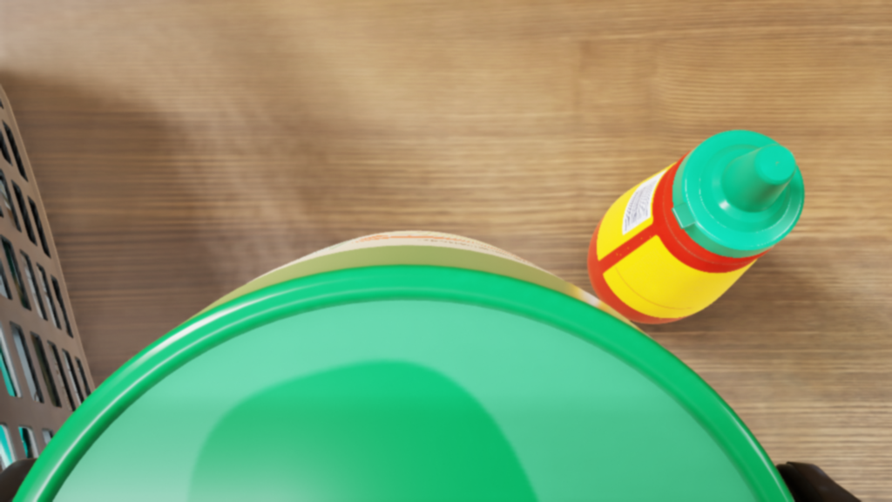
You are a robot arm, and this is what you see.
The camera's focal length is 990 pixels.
Measured at the fingertips, my distance to the plastic basket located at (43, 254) is three hundred forty-eight millimetres.
